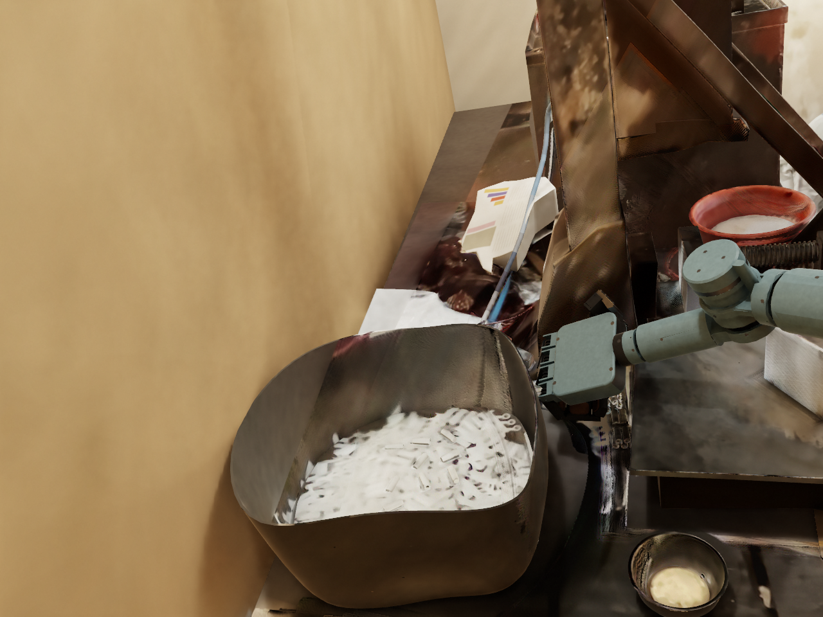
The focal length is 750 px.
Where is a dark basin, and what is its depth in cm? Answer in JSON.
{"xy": [307, 388], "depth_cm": 104.4}
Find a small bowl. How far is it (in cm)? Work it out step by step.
Location: (663, 578)
Edge pixels: (628, 574), (728, 574)
Size in pixels = 728 - 628 = 100 px
Physical size ≈ 10.1 cm
Depth = focal length × physical size / size in pixels = 750 × 10.1 / 100 = 75.8 cm
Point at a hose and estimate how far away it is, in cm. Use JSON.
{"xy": [512, 257], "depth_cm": 121.9}
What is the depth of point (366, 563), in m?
0.81
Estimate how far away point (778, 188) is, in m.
1.25
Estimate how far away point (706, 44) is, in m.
0.84
